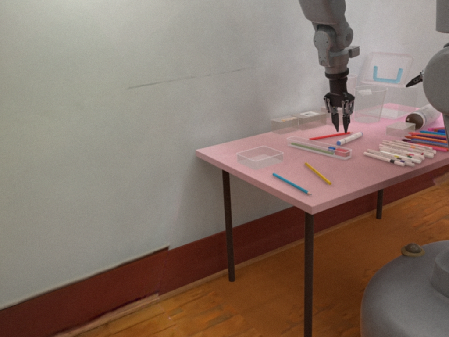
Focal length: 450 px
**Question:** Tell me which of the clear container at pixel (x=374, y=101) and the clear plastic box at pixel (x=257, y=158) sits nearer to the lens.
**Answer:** The clear plastic box.

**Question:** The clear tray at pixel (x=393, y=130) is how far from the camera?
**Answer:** Approximately 5 feet.

